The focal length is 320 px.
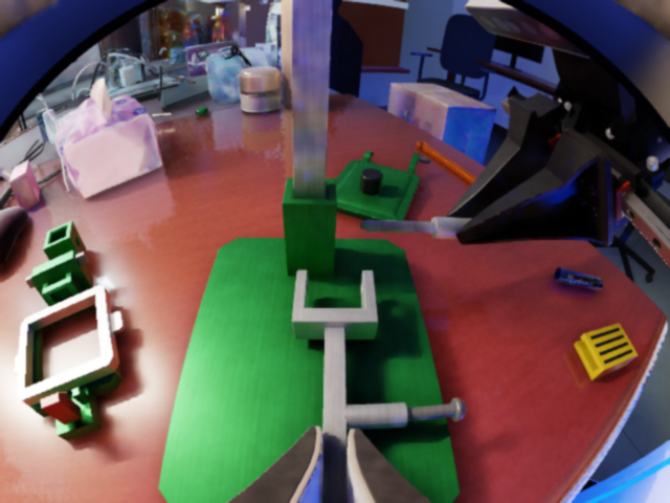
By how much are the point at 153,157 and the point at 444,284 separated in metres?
0.29

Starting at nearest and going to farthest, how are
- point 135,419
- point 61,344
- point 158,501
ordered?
point 158,501 → point 135,419 → point 61,344

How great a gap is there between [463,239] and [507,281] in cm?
6.9

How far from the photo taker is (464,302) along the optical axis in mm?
178

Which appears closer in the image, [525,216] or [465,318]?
[525,216]

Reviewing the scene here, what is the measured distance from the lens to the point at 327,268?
0.16 meters

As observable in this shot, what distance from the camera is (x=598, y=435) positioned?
0.11 metres

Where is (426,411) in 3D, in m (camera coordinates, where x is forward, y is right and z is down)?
(0.099, 0.032, 0.056)

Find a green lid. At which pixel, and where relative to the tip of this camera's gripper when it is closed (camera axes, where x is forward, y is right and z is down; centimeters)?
(388, 199), offset (14.8, 4.1, -10.1)

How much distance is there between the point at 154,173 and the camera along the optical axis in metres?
0.29

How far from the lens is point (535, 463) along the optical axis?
0.10 meters

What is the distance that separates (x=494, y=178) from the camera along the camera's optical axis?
149 millimetres

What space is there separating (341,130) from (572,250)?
295mm

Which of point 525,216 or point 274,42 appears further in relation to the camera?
point 274,42

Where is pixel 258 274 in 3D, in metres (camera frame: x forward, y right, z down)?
(0.165, -0.041, 0.012)

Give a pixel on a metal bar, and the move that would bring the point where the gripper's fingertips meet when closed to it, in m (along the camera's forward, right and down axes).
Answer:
[314, 67], offset (0.011, -0.007, -0.128)

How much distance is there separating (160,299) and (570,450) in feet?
0.79

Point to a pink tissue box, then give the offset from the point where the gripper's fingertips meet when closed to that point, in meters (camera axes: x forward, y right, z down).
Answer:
[81, 138], offset (0.127, -0.239, -0.167)

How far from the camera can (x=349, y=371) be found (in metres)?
0.12

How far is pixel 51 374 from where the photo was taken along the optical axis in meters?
0.12
